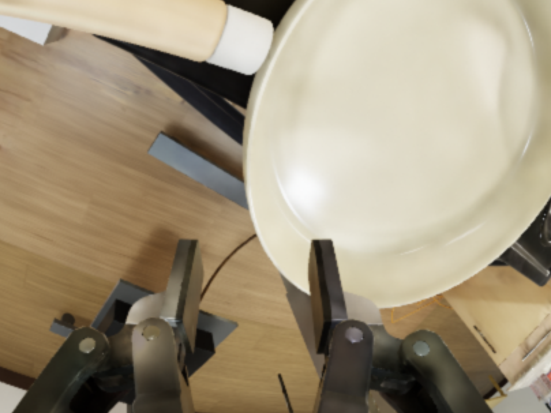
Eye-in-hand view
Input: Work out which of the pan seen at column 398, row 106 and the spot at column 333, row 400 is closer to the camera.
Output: The spot at column 333, row 400
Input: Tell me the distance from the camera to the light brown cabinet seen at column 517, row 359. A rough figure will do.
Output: 131 cm
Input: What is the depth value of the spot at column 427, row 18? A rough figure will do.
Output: 19 cm
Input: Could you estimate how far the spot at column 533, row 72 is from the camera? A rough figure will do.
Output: 23 cm
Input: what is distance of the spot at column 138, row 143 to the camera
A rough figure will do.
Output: 109 cm
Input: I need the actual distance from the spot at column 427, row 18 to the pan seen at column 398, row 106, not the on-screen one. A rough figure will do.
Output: 6 cm
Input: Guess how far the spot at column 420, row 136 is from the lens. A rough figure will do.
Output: 24 cm
